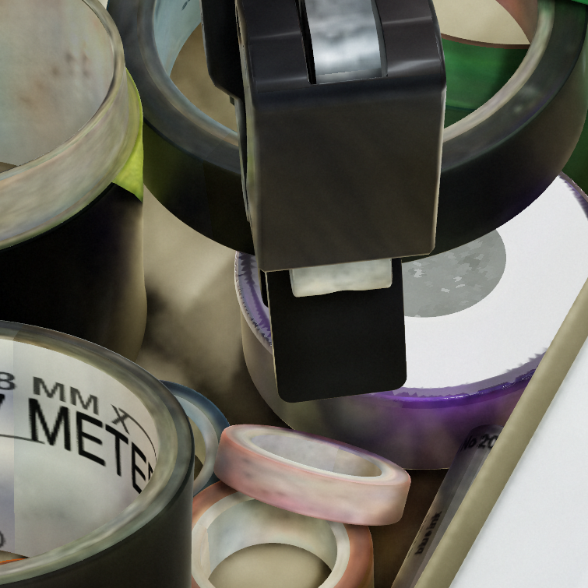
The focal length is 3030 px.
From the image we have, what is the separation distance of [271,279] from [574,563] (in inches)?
3.41

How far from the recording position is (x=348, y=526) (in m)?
0.549

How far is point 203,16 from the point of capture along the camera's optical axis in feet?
1.504

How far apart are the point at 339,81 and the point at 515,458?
0.085 m

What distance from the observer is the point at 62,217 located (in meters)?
0.547

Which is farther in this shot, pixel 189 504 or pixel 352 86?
pixel 189 504

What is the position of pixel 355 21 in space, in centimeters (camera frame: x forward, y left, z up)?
(41.6, -0.8, 3.7)

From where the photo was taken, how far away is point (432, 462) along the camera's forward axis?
57.3 cm

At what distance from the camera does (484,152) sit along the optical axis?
568mm

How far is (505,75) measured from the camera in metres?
0.613

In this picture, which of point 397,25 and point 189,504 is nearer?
point 397,25

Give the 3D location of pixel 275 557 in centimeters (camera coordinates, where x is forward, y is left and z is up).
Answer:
(56.3, 0.3, -4.9)

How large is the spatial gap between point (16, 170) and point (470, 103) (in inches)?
4.39

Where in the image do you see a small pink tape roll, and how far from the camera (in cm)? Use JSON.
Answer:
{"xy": [313, 459], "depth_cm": 57.0}

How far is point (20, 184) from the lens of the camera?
0.538m

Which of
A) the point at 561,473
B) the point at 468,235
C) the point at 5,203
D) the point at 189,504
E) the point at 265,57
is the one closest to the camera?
the point at 265,57

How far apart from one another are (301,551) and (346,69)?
16.9cm

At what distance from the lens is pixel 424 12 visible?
0.417 m
